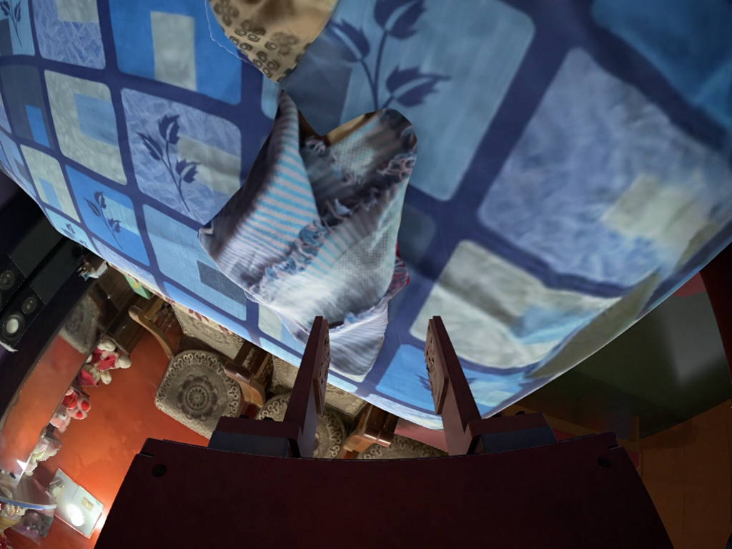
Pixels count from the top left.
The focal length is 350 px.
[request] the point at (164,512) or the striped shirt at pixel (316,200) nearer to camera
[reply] The point at (164,512).
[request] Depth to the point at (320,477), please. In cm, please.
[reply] 7.6 cm.
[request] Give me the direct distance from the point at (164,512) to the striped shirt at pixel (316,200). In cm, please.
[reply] 28.1 cm.
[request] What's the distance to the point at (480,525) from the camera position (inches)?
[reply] 2.4 in.
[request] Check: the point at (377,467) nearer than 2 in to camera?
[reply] No.
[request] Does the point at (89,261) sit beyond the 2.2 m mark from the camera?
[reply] No.
